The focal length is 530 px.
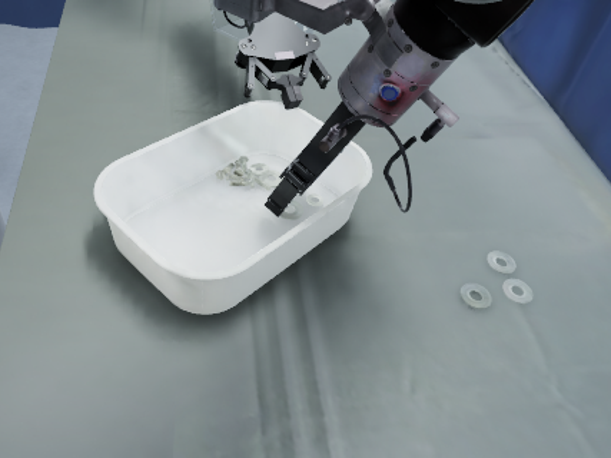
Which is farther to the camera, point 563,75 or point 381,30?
point 563,75

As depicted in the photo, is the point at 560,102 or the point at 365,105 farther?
the point at 560,102

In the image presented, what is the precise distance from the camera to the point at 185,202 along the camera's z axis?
524mm

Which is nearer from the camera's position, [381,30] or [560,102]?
[381,30]

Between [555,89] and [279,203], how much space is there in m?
0.504

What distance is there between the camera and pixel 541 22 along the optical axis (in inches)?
30.07

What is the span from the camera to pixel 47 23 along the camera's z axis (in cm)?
94.6

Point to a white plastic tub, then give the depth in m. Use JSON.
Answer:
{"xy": [202, 241], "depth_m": 0.492}

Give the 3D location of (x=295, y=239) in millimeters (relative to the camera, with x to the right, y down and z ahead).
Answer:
(-9, 9, 450)

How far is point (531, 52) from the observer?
79.0 centimetres

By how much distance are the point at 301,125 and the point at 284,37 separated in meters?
0.091

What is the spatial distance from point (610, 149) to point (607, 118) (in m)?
0.040

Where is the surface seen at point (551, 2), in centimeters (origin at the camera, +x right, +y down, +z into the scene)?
(34.4, -31.7, 74.1)

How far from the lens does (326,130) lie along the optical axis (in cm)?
42.5

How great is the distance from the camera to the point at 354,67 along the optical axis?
0.383 metres

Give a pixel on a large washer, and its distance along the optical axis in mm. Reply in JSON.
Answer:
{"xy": [482, 305], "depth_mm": 485}

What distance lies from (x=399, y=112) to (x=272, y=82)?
19.0cm

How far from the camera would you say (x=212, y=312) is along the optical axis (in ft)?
1.423

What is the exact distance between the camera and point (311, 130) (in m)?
0.553
